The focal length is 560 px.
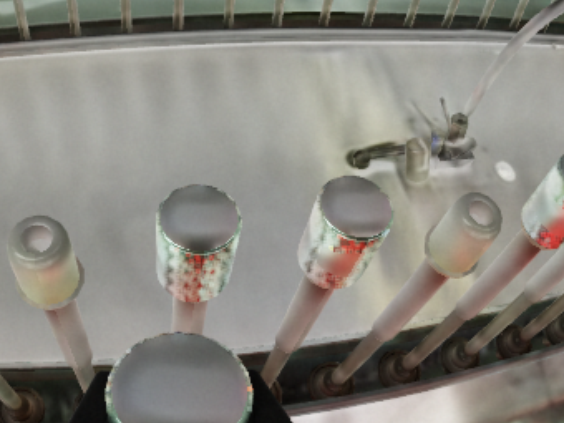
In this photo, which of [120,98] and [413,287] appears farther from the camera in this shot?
[120,98]

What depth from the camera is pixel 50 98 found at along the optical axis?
458 mm

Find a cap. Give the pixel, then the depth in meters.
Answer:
[196,397], 0.090 meters

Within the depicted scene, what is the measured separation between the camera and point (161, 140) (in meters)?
0.450

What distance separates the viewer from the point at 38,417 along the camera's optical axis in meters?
0.312

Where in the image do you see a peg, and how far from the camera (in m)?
(478, 292), 0.274 m

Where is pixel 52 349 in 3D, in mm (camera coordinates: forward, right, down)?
(332, -145, 92)

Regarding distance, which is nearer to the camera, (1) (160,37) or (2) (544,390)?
(2) (544,390)

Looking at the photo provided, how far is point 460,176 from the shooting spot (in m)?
0.483

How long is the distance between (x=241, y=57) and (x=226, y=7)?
0.169 ft

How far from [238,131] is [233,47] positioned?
0.116m

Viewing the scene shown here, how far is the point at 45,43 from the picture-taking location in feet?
1.587

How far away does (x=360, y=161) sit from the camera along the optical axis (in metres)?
0.459

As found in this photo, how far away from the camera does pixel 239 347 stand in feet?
1.180

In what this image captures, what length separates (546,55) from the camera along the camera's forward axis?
24.79 inches

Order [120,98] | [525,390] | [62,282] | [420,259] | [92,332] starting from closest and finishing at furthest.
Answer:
[62,282], [92,332], [525,390], [420,259], [120,98]

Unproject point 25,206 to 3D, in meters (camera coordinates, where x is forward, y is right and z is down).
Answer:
(0.390, -0.192, -0.002)

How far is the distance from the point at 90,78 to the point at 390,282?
1.041ft

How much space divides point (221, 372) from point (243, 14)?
51.3 centimetres
